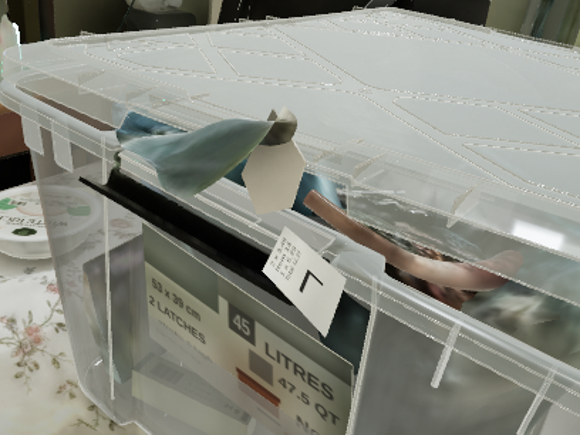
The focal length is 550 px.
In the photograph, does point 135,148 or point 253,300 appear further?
point 253,300

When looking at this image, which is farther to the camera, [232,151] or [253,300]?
[253,300]

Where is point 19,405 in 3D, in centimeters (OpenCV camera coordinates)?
(-21.7, 15.1, 42.8)

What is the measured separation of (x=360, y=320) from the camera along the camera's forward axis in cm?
23.8

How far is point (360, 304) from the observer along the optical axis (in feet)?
0.78

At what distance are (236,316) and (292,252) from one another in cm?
9.5

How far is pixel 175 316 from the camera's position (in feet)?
1.08

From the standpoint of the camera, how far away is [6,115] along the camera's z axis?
688mm

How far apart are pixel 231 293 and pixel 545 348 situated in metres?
0.14

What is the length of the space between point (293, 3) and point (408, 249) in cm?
62.7

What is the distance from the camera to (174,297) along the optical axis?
321mm

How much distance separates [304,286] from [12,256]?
464mm

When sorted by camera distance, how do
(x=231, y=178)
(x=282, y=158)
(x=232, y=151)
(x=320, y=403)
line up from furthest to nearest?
(x=320, y=403)
(x=231, y=178)
(x=282, y=158)
(x=232, y=151)

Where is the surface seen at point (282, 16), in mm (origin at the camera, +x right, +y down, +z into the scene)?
(-12, -294, 789)

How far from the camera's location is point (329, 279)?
0.20 metres

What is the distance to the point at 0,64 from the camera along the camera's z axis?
70.7 cm

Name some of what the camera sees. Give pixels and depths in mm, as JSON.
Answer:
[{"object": "white paper slip", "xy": [319, 276], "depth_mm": 203}]

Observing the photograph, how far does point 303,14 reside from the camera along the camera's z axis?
791 millimetres
